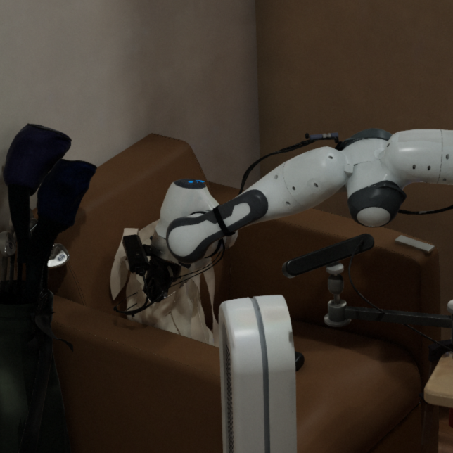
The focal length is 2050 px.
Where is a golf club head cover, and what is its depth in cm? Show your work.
Position in the image: (54, 188)
Endpoints: (24, 282), (75, 160)
Apparent span = √((75 - 24)² + (282 - 160)²) = 132 px
Physical span ≈ 28.6 cm
Depth = focal length · physical span / apparent span = 2050 · 28.6 / 132 = 444.2 cm
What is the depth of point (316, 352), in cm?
476.6
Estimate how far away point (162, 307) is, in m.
4.457
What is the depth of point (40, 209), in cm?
441.5
